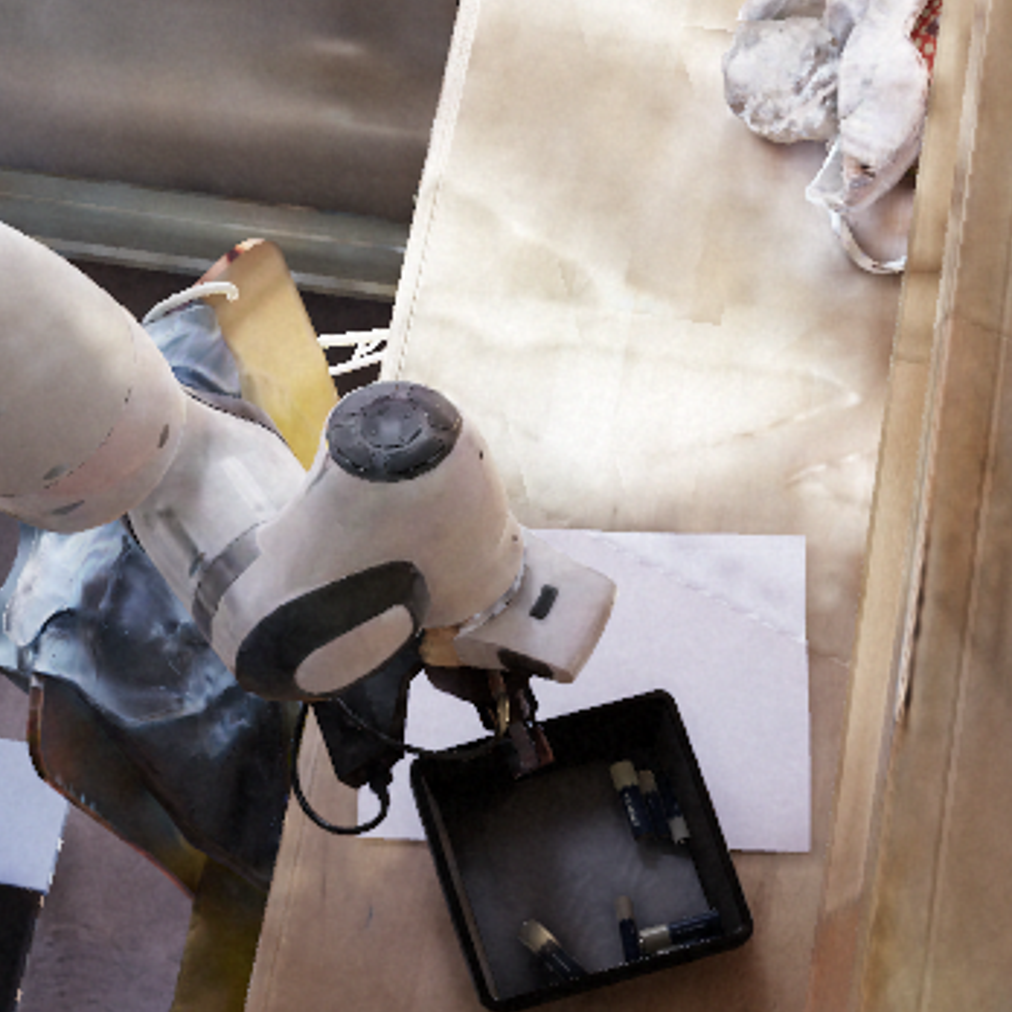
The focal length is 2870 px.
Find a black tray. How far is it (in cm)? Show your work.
Position in the image: (548, 862)
Endpoints: (442, 892), (715, 812)
Apparent size = √((715 - 442)² + (892 - 812)²) = 284 px
Actual size ≈ 17.1 cm
Distance from the camera = focal length · actual size / apparent size = 2870 · 17.1 / 284 = 172.8 cm
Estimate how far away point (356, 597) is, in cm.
147.2
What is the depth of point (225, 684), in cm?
187.7
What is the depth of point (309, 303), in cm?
283.0
